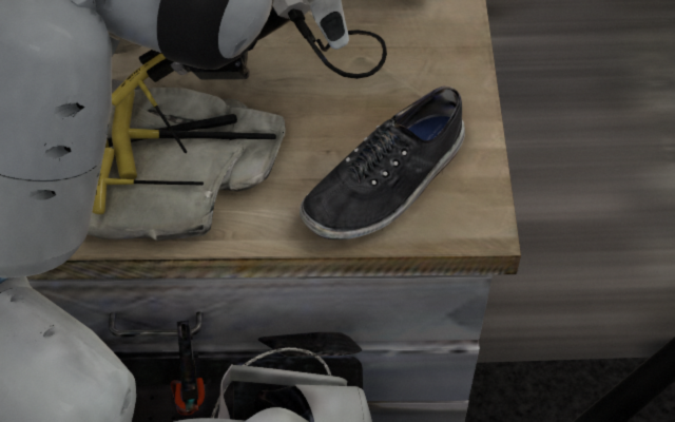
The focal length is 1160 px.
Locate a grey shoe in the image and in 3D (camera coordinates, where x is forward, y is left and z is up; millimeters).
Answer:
(380, 159), at (1268, -47, 56)

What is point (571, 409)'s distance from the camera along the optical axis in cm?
211.0

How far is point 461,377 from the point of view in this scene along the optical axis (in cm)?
148.1

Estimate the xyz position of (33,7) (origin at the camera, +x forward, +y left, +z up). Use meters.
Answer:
(0.737, 0.194, 0.129)

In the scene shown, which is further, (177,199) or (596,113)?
(596,113)

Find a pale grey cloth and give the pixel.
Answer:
[240, 173]

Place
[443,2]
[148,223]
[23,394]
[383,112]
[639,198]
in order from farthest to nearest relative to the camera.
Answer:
[639,198] > [443,2] > [383,112] > [148,223] > [23,394]

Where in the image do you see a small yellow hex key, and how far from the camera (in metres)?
(104, 170), 1.282 metres

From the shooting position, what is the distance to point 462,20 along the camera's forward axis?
1.488 m

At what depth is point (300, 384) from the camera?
1.247 m

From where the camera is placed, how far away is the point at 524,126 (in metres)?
2.516

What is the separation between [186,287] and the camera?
1.318 m

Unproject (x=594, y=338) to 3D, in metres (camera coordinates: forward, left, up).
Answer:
(2.199, -0.488, -0.242)

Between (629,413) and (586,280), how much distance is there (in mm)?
1370

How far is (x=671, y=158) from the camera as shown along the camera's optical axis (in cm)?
246.0

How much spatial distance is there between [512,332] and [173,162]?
3.566 ft

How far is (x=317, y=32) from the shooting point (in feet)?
4.835

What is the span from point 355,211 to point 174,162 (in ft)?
0.697

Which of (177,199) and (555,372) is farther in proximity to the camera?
(555,372)

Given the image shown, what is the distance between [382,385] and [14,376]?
73.1 cm
